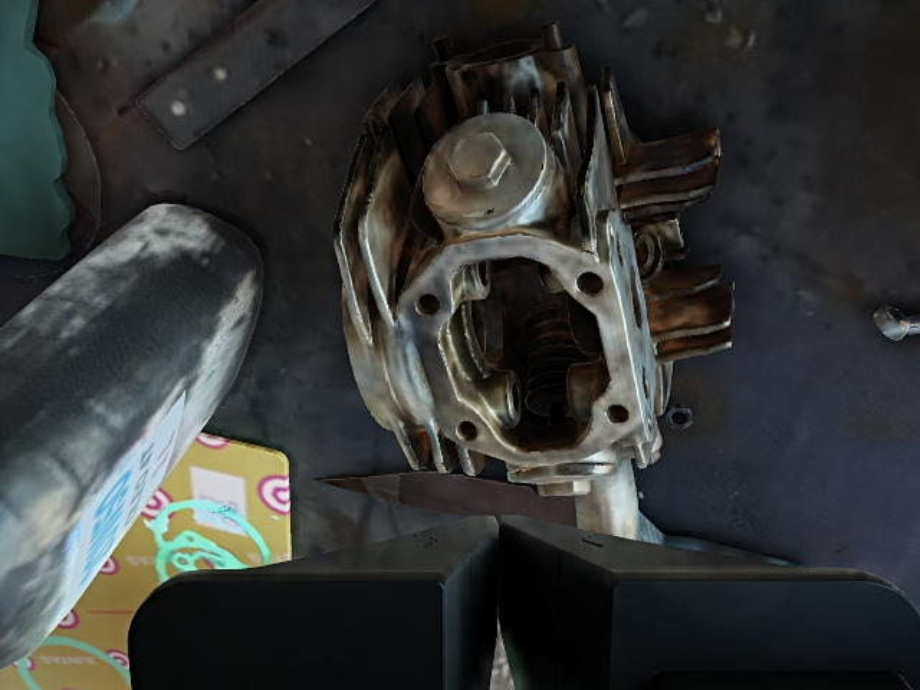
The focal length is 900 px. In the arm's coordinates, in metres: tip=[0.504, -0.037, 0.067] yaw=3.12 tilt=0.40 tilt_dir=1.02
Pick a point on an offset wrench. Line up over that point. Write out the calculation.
Offset wrench: pixel (889, 316)
Where the gripper would land: (571, 234)
Gap right in the image ≈ 0.112 m
Gap up in the image ≈ -0.060 m
Image right, in the arm's axes = (cos(yaw), sin(yaw)) = (cos(3.12), sin(3.12)) = (-1.000, 0.022)
Image up, in the arm's axes = (-sin(yaw), cos(yaw)) = (-0.022, -1.000)
Move = gap right * image right + gap up * image up = 0.112 * (-1.000, 0.022) + (-0.060) * (-0.022, -1.000) = (-0.111, 0.062) m
New position = tip + move = (0.504, -0.037) + (-0.111, 0.062) = (0.393, 0.025) m
Length of the move = sqrt((-0.111)^2 + 0.062^2) = 0.127 m
Lined up before the move (within 0.02 m)? 0.127 >= 0.02, so no
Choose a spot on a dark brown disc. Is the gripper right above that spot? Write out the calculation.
Dark brown disc: pixel (88, 216)
Where the gripper would land: (571, 234)
Gap right in the image ≈ -0.216 m
Gap up in the image ≈ -0.055 m (measured in the arm's xy plane; from this camera angle, the point appears above the landing spot)
Image right, in the arm's axes = (cos(yaw), sin(yaw)) = (cos(3.12), sin(3.12)) = (-1.000, 0.022)
Image up, in the arm's axes = (-sin(yaw), cos(yaw)) = (-0.022, -1.000)
Move = gap right * image right + gap up * image up = -0.216 * (-1.000, 0.022) + (-0.055) * (-0.022, -1.000) = (0.217, 0.050) m
New position = tip + move = (0.504, -0.037) + (0.217, 0.050) = (0.721, 0.013) m
Length of the move = sqrt(0.217^2 + 0.050^2) = 0.223 m
Lined up (within 0.02 m)? 0.223 >= 0.02, so no
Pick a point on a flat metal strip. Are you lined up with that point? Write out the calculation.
Flat metal strip: pixel (236, 59)
Where the gripper would land: (571, 234)
Gap right in the image ≈ -0.134 m
Gap up in the image ≈ 0.018 m
Image right, in the arm's axes = (cos(yaw), sin(yaw)) = (cos(3.12), sin(3.12)) = (-1.000, 0.022)
Image up, in the arm's axes = (-sin(yaw), cos(yaw)) = (-0.022, -1.000)
Move = gap right * image right + gap up * image up = -0.134 * (-1.000, 0.022) + 0.018 * (-0.022, -1.000) = (0.134, -0.021) m
New position = tip + move = (0.504, -0.037) + (0.134, -0.021) = (0.638, -0.058) m
Length of the move = sqrt(0.134^2 + (-0.021)^2) = 0.136 m
Lined up (within 0.02 m)? 0.136 >= 0.02, so no
